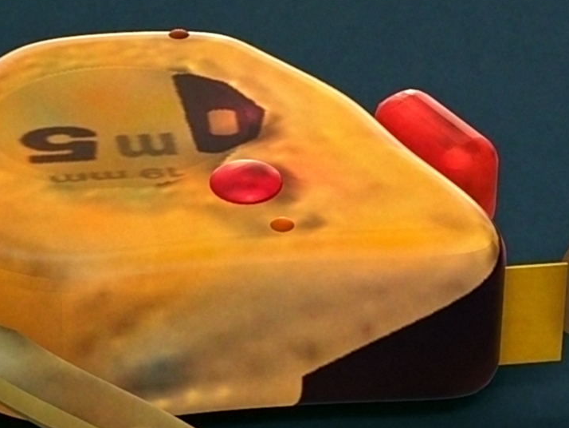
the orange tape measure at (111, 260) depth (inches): 20.9
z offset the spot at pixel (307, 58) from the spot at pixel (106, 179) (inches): 3.4
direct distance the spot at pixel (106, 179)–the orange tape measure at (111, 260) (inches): 0.7
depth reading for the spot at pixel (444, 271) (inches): 21.1
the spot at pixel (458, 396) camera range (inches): 21.7
